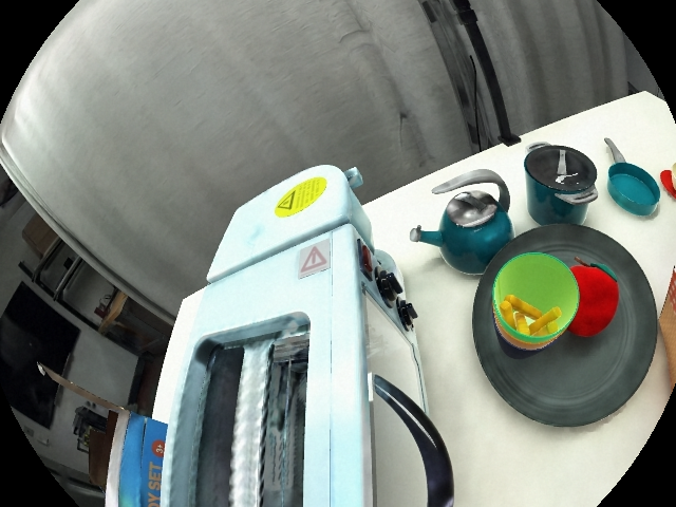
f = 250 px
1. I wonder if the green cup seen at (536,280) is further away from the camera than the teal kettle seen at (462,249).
No.
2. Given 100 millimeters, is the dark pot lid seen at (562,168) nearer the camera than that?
No.
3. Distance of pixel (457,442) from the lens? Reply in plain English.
From where the picture was taken, pixel (457,442) is about 195 millimeters away.
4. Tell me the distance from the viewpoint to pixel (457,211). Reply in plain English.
The estimated depth of pixel (457,211) from the camera is 295 millimeters.
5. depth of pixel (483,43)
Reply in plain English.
Looking through the camera, pixel (483,43) is about 298 millimeters away.
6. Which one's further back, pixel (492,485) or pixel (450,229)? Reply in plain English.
Depth comparison of pixel (492,485) and pixel (450,229): the farther is pixel (450,229).
